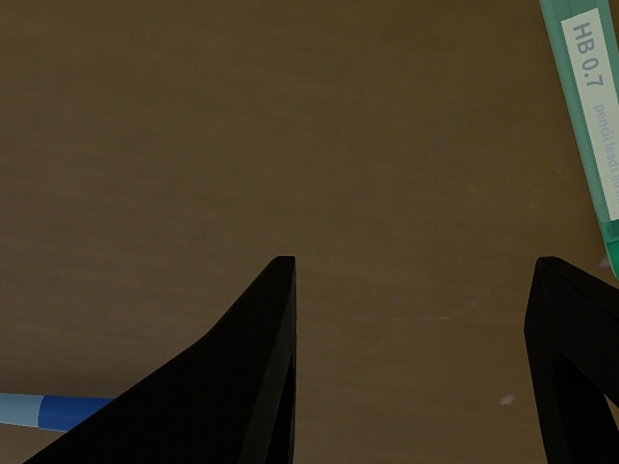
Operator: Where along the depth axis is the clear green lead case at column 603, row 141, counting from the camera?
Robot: about 14.9 centimetres
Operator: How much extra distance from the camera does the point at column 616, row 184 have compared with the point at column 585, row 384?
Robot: about 5.6 centimetres
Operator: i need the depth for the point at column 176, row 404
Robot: about 6.1 centimetres
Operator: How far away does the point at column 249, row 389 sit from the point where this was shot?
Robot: about 6.3 centimetres
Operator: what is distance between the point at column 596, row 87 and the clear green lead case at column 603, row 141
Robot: about 1.3 centimetres
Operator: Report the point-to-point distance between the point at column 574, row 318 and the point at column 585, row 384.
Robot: about 1.3 centimetres
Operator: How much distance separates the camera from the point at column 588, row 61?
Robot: about 13.8 centimetres
